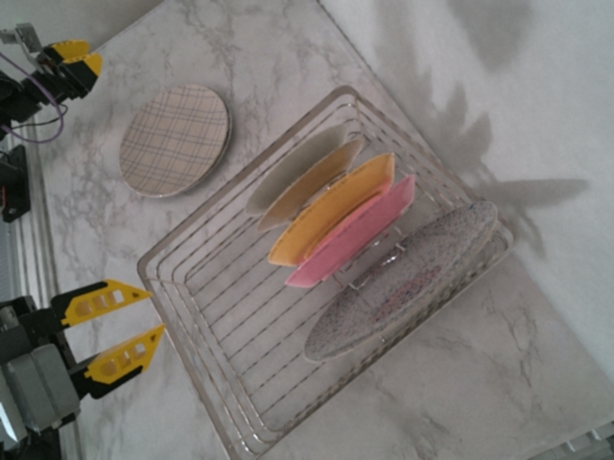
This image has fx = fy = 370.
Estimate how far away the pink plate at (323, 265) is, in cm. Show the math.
Actual span ≈ 16.8 cm
Edges: (295, 286), (414, 186)
Span in the image = √((414 - 295)² + (286 - 186)²) = 155 px
Depth = focal length · actual span / span in the image = 370 · 16.8 / 155 = 40.1 cm
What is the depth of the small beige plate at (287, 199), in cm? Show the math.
Actual span ≈ 17.6 cm
Edges: (258, 232), (363, 140)
Span in the image = √((363 - 258)² + (232 - 140)²) = 140 px
Depth = focal length · actual span / span in the image = 370 · 17.6 / 140 = 46.5 cm
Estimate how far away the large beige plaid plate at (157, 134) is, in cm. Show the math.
Actual span ≈ 24.2 cm
Edges: (127, 185), (217, 95)
Span in the image = √((217 - 127)² + (185 - 95)²) = 127 px
Depth = focal length · actual span / span in the image = 370 · 24.2 / 127 = 70.5 cm
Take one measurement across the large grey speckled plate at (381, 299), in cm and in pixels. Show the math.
Actual span ≈ 22.8 cm
Edges: (308, 361), (494, 205)
Span in the image = √((494 - 308)² + (361 - 205)²) = 243 px
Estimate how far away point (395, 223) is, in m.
0.55
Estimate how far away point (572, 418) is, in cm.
41.3
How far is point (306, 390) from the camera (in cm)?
51.3
